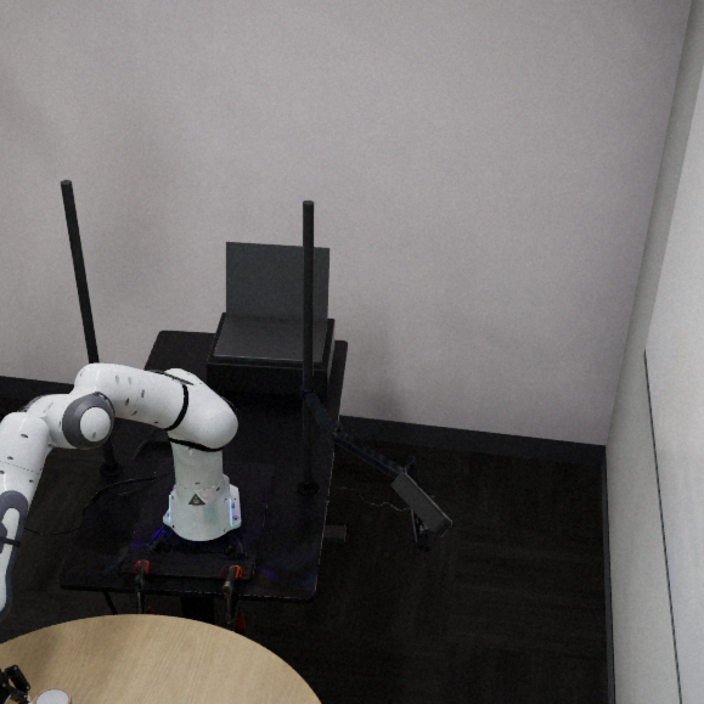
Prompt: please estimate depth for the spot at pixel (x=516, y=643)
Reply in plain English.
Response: From the lens, the spot at pixel (x=516, y=643) is about 3.53 m away.

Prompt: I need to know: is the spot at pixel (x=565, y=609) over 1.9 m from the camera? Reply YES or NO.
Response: YES

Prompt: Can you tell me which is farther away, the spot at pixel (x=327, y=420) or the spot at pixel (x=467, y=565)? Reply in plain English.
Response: Given the spot at pixel (x=327, y=420) and the spot at pixel (x=467, y=565), the farther one from the lens is the spot at pixel (x=467, y=565).

